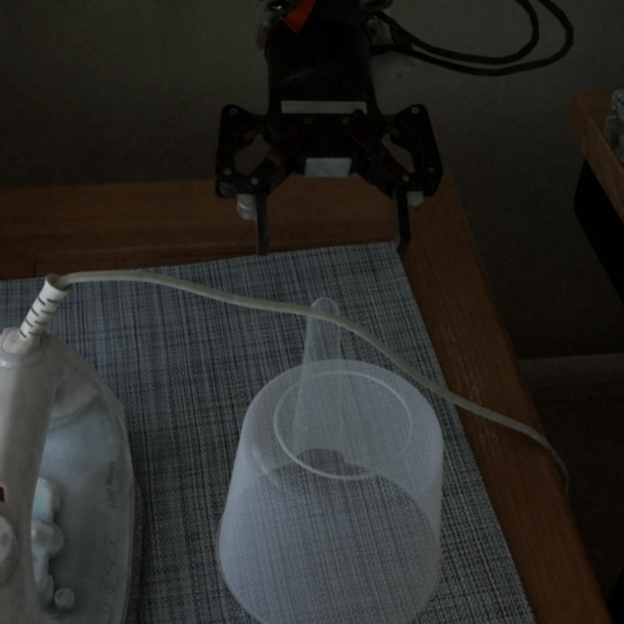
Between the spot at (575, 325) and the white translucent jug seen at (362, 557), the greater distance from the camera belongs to the spot at (575, 325).
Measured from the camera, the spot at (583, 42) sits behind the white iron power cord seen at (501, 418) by 48.1 centimeters.
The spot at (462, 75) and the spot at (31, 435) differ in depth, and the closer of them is the spot at (31, 435).
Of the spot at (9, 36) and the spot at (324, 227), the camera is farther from the spot at (9, 36).
